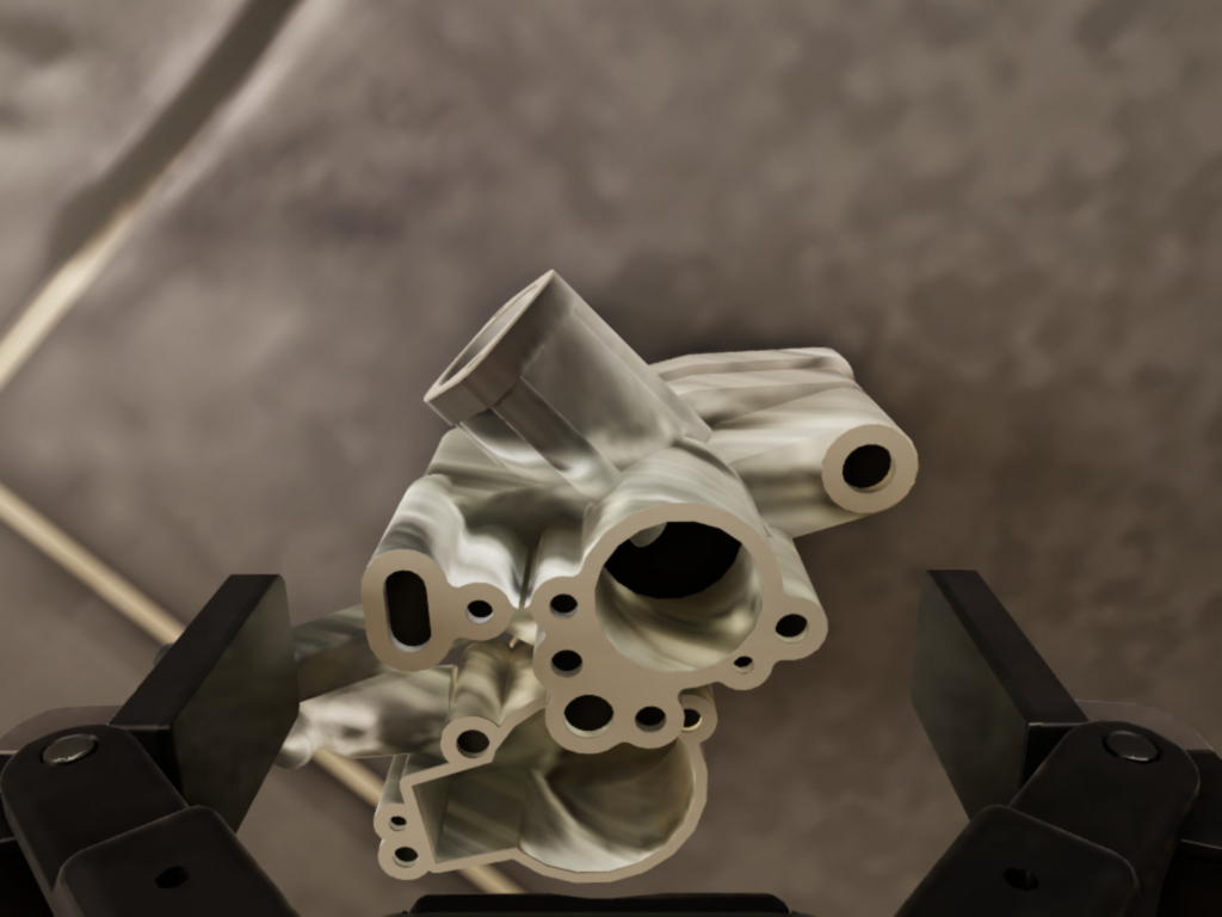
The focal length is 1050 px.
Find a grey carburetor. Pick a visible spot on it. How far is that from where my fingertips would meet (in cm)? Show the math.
Where the fingertips would meet: at (604, 600), depth ≈ 15.7 cm
Grey carburetor: at (578, 546), depth ≈ 15.3 cm
Ahead = object depth - fingertip depth = 15.3 - 15.7 = -0.4 cm
Right of the fingertips ≈ -0.4 cm
Down from the fingertips ≈ -0.8 cm
Total distance = √(ahead² + right² + down²) = √((-0.4)² + (-0.4)² + (-0.8)²) = 1.0 cm
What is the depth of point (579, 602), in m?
0.145
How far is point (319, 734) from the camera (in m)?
0.179
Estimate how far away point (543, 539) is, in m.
0.162
